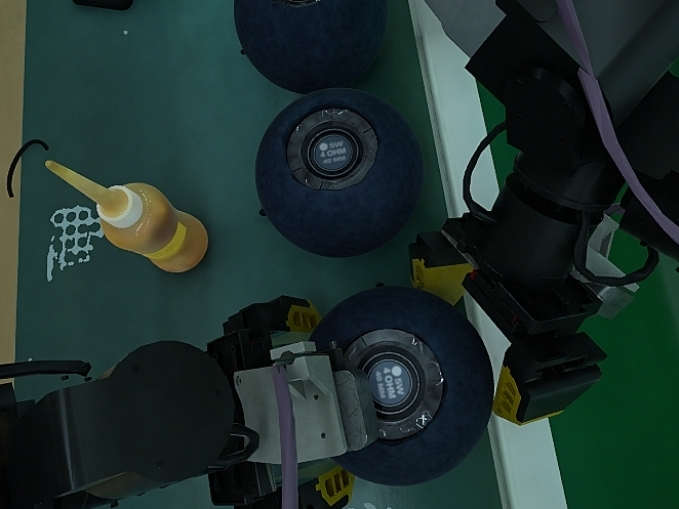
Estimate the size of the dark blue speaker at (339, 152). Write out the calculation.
Real size ~ 12.2 cm
Edges: (339, 88), (339, 257)
Size in pixels = 257 - 88 = 169 px
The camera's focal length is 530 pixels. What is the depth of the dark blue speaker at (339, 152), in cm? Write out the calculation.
Distance from the camera = focal length * real size / size in pixels = 530 * 12.2 / 169 = 38.3 cm
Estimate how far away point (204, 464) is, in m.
0.21
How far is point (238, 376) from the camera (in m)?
0.32
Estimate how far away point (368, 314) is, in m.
0.32
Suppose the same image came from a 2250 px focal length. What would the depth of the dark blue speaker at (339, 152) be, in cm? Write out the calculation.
Distance from the camera = focal length * real size / size in pixels = 2250 * 12.2 / 169 = 162.4 cm
